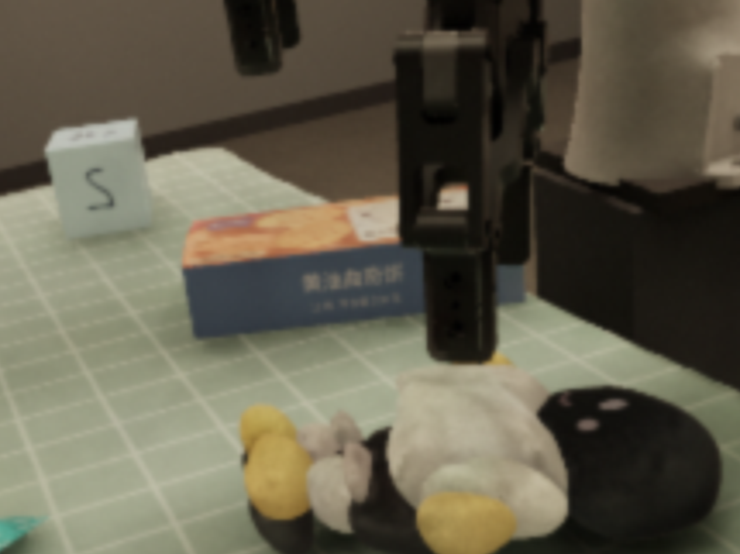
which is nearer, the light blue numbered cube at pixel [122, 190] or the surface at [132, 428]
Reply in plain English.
The surface at [132, 428] is closest.
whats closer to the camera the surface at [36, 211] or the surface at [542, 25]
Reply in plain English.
The surface at [542, 25].
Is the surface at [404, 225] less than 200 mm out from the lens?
nope
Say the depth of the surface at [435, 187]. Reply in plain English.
Looks like 360 mm.
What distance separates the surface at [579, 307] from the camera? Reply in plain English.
928 mm from the camera.
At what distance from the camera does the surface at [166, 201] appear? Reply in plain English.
Somewhere near 984 mm.
